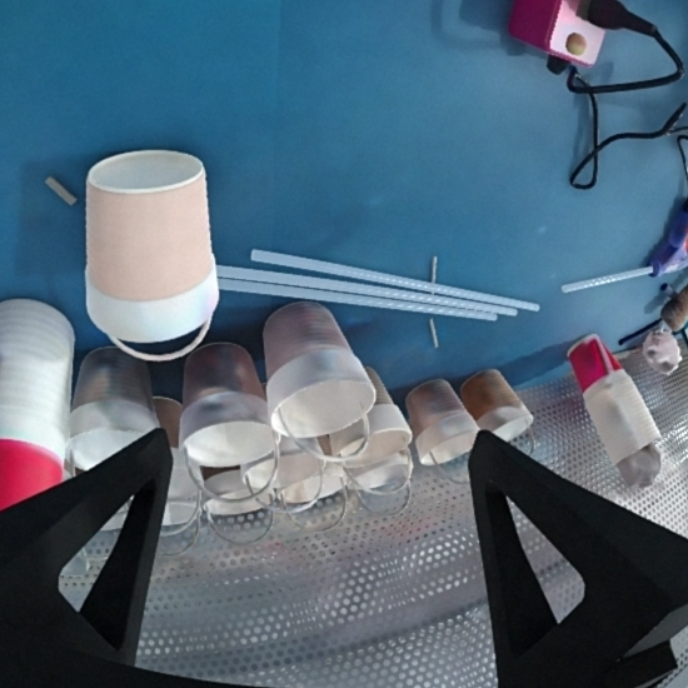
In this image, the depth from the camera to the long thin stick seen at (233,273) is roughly 0.256 meters.
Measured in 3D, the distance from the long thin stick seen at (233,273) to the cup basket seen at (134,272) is 0.094 meters.
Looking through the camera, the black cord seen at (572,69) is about 0.178 meters away.
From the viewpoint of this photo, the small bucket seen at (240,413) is 0.266 meters away.
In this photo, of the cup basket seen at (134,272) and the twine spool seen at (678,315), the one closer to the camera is the cup basket.
